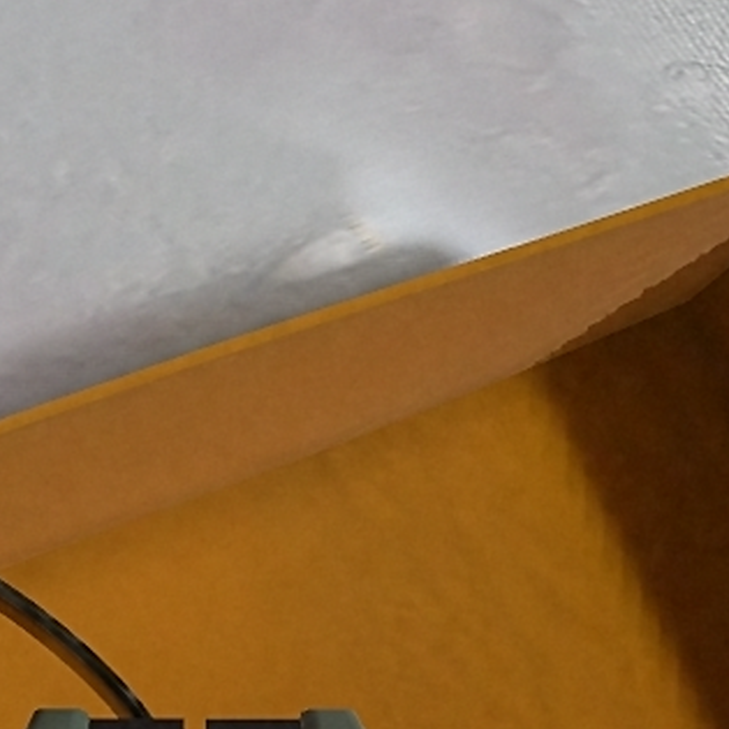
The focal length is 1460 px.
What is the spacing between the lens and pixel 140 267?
228 mm

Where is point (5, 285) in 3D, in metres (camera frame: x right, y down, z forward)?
(-0.056, -0.012, 0.224)

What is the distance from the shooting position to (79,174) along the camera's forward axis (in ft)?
0.786

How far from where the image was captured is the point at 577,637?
0.701 feet

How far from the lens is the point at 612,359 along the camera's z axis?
0.227 metres

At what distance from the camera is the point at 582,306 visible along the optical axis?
19.6 cm

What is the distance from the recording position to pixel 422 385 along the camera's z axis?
0.202 meters

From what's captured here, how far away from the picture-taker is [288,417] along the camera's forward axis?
189 mm

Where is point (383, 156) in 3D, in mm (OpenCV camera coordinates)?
(3, -35, 251)

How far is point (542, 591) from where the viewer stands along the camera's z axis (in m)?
0.215

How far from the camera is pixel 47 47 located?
25.6 centimetres

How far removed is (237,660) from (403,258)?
0.232ft

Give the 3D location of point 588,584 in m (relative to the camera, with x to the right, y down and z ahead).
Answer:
(0.032, 0.032, 0.216)

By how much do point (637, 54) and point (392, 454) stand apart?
0.102 m
